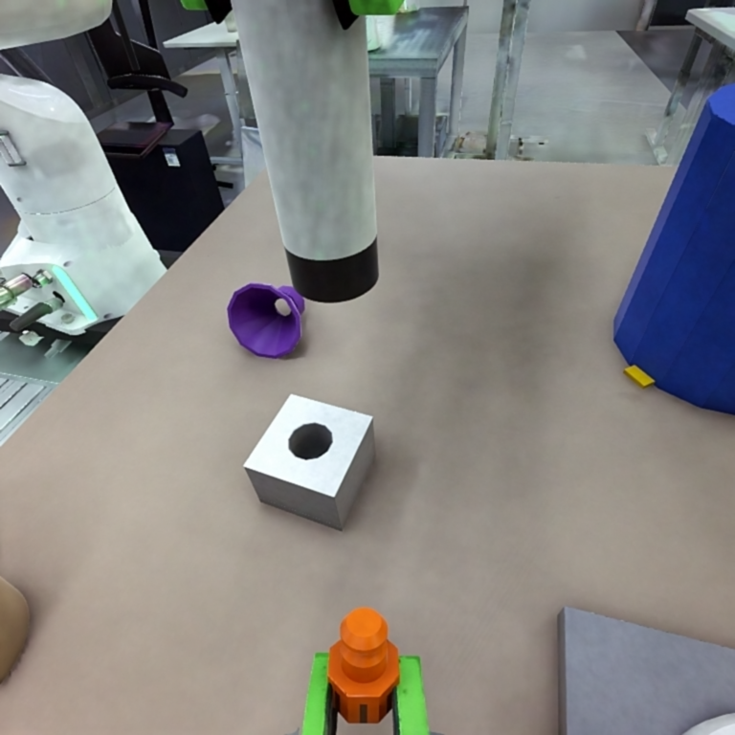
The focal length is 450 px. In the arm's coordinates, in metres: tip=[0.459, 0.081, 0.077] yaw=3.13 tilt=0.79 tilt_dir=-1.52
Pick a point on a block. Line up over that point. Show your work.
Block: at (324, 489)
Going straight down, the gripper lands at: (376, 729)
Offset right in the picture ≈ -0.024 m
Offset up in the picture ≈ 0.092 m
Picture right, in the arm's axes = (cos(yaw), sin(yaw)) = (cos(3.13), sin(3.13)) = (-1.000, 0.012)
Picture up, in the arm's axes = (-sin(yaw), cos(yaw)) = (-0.012, -1.000)
Move = offset right * picture right + offset up * picture up = -0.024 * (-1.000, 0.012) + 0.092 * (-0.012, -1.000) = (0.023, -0.092) m
Goal = tip + move = (0.459, 0.081) + (0.023, -0.092) = (0.482, -0.011) m
Length of the move = sqrt(0.023^2 + (-0.092)^2) = 0.095 m
Lined up already (within 0.02 m)? 0.095 >= 0.02, so no
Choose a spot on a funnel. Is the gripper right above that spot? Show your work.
Funnel: at (270, 325)
Going straight down, the gripper lands at: (376, 729)
Offset right in the picture ≈ -0.085 m
Offset up in the picture ≈ 0.260 m
Picture right, in the arm's axes = (cos(yaw), sin(yaw)) = (cos(3.13), sin(3.13)) = (-1.000, 0.012)
Picture up, in the arm's axes = (-sin(yaw), cos(yaw)) = (-0.012, -1.000)
Move = offset right * picture right + offset up * picture up = -0.085 * (-1.000, 0.012) + 0.260 * (-0.012, -1.000) = (0.082, -0.261) m
Goal = tip + move = (0.459, 0.081) + (0.082, -0.261) = (0.541, -0.180) m
Length of the move = sqrt(0.082^2 + (-0.261)^2) = 0.274 m
Lined up (within 0.02 m)? 0.274 >= 0.02, so no
